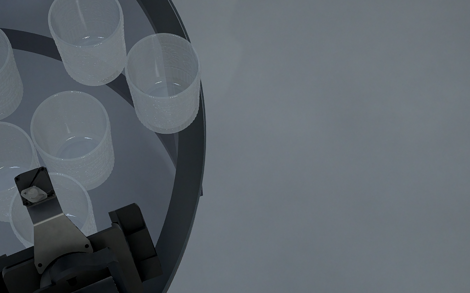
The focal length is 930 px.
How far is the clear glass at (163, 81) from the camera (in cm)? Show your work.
Real size ≈ 11.3 cm
Opposite edges: (163, 32), (163, 133)
Size in pixels = 133 − 32 = 101 px
Distance = focal length × real size / size in pixels = 930 × 11.3 / 101 = 104.0 cm
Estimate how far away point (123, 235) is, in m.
0.769
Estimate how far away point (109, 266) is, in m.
0.714
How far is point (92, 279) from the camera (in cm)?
71.7
